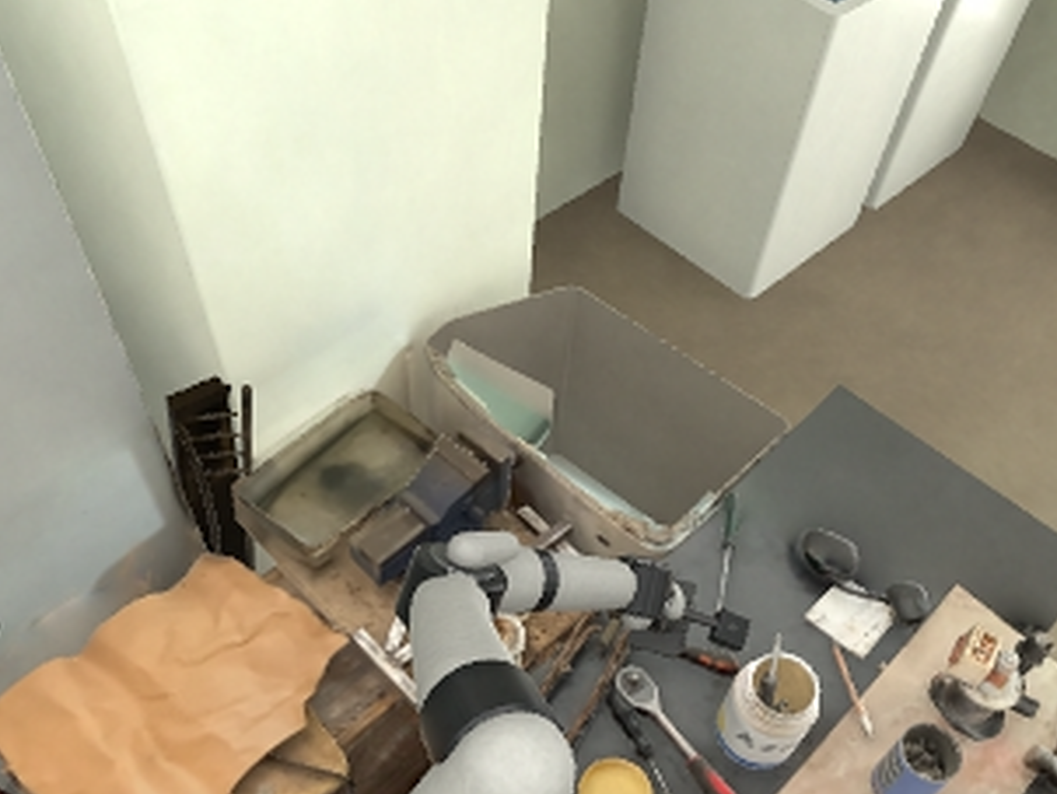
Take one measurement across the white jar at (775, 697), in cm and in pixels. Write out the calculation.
Physical size ≈ 15.4 cm
Edge pixels: (731, 757), (803, 661)
Apparent size = √((803 − 731)² + (757 − 661)²) = 120 px
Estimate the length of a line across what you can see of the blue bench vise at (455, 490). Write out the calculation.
Physical size ≈ 26.9 cm
Edge pixels: (374, 581), (500, 441)
Apparent size = √((500 − 374)² + (581 − 441)²) = 188 px
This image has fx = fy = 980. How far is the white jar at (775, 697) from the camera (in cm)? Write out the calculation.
Distance from the camera = focal length × physical size ÷ apparent size = 980 × 15.4 ÷ 120 = 125.8 cm
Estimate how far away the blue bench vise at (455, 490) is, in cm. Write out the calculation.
Distance from the camera = focal length × physical size ÷ apparent size = 980 × 26.9 ÷ 188 = 140.2 cm
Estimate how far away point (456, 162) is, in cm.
145.6
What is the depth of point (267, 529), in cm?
147.3
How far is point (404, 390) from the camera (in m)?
1.738
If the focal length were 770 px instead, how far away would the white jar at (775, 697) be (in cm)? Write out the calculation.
Distance from the camera = focal length × physical size ÷ apparent size = 770 × 15.4 ÷ 120 = 98.8 cm
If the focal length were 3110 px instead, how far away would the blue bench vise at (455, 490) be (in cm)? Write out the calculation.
Distance from the camera = focal length × physical size ÷ apparent size = 3110 × 26.9 ÷ 188 = 445.0 cm
